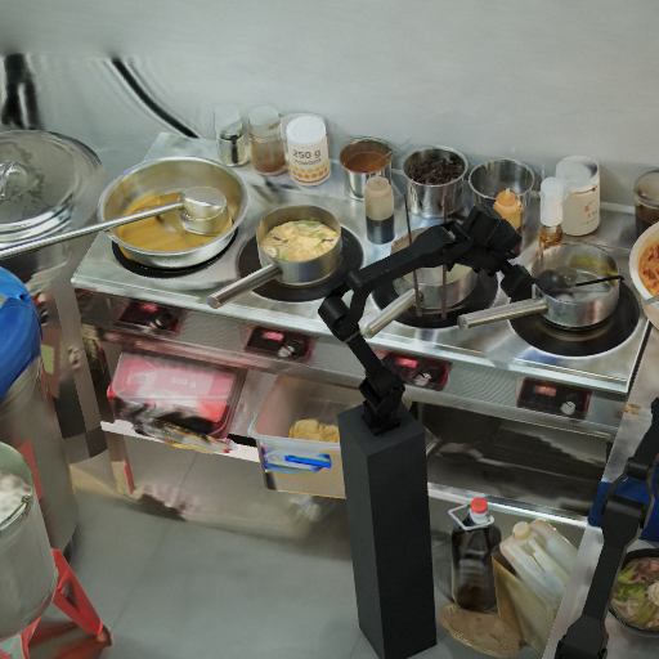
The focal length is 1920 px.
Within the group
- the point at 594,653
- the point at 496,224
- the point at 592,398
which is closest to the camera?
the point at 594,653

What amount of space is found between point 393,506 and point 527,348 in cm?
45.8

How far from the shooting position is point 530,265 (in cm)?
443.0

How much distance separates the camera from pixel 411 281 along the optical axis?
429.4cm

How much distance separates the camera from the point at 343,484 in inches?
176.72

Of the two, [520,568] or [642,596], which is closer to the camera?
[642,596]

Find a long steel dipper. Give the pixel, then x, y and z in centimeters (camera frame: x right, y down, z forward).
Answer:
[196, 213], at (-31.1, -27.2, 448.5)

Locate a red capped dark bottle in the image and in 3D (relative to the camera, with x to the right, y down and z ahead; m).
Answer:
(475, 554), at (0.346, 0.531, 4.540)

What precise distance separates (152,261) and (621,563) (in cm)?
145.3

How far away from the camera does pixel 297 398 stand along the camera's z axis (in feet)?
15.373

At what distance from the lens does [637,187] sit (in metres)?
4.373

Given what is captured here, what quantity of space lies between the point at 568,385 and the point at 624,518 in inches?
28.92

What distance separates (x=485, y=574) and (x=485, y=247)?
1023 millimetres

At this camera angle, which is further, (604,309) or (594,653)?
(604,309)

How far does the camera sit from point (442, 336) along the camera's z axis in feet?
14.067

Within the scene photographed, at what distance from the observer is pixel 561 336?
167.63 inches

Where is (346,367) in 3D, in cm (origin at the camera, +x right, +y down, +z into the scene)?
(4.0, 8.7, 440.5)

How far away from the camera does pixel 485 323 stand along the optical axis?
4.156 m

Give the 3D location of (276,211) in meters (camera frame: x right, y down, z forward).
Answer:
(-0.125, -0.276, 4.500)

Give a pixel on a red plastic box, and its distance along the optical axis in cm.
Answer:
(178, 435), 456.1 cm
